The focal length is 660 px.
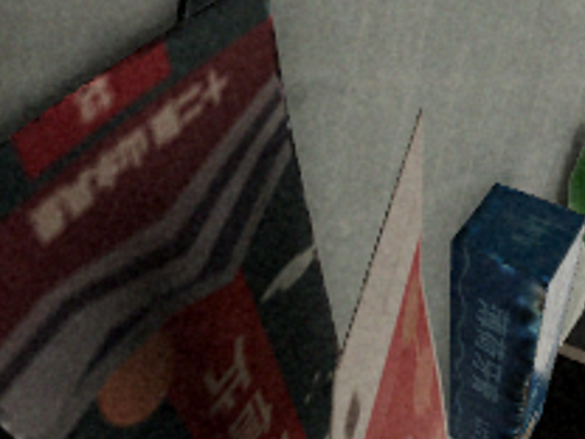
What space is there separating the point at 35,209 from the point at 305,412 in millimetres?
135

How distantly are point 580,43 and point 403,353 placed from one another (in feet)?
1.07

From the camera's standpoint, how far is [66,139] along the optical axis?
0.362 ft

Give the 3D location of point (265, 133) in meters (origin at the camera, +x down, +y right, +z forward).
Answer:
(-0.020, -0.006, 0.155)

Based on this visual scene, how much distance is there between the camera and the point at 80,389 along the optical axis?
0.428 feet

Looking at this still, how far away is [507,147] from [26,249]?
270mm

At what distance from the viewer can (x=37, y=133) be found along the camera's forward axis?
0.10 metres

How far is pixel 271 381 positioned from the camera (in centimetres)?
19.3

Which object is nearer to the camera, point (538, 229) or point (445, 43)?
point (445, 43)

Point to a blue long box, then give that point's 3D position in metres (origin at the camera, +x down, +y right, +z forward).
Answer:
[502,277], at (0.028, 0.096, 0.297)

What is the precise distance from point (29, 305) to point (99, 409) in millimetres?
34

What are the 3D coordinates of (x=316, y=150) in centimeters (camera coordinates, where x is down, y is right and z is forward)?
(-1.9, 0.7, 18.5)

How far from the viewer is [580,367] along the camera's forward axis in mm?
1157

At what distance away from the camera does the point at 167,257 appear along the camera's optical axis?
141 millimetres

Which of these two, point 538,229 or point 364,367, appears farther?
point 538,229

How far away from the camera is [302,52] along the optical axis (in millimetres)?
163

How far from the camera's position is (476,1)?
0.23 meters
